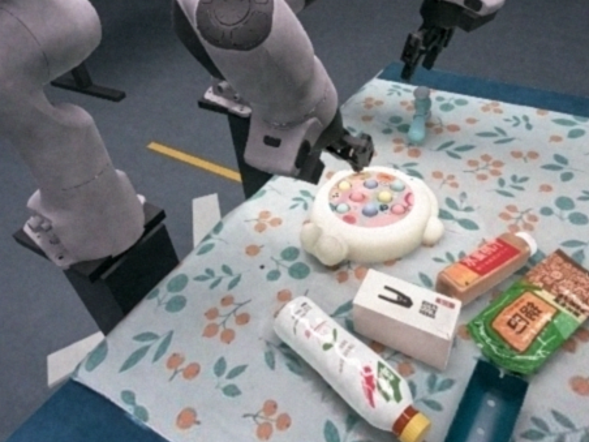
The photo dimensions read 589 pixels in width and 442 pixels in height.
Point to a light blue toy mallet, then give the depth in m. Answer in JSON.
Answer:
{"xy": [424, 112], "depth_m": 0.961}

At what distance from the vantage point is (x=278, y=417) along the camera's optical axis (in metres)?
0.58

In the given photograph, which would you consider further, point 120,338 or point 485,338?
point 120,338

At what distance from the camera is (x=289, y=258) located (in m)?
0.76

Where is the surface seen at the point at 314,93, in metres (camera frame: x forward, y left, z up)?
(0.465, -0.020, 0.129)

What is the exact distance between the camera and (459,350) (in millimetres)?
614

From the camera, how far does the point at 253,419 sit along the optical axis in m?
0.58

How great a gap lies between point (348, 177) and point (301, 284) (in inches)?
8.32

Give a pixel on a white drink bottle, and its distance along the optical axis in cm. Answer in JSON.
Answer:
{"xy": [356, 369], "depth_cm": 54.6}

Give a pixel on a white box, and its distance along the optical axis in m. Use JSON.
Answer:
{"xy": [408, 307], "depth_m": 0.599}

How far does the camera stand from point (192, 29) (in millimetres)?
443

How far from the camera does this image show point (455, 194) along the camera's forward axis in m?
0.82

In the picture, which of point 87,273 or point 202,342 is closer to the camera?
point 202,342

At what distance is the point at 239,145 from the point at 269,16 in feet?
2.65

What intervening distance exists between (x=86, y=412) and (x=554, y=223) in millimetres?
732

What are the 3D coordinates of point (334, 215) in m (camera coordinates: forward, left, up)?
(0.745, -0.063, 0.009)

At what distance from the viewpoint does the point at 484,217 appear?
77.8cm

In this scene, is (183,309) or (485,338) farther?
(183,309)

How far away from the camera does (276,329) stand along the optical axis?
2.040 feet

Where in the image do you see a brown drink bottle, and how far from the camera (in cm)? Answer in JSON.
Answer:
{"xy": [508, 261], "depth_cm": 65.3}

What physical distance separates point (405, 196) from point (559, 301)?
0.866 feet
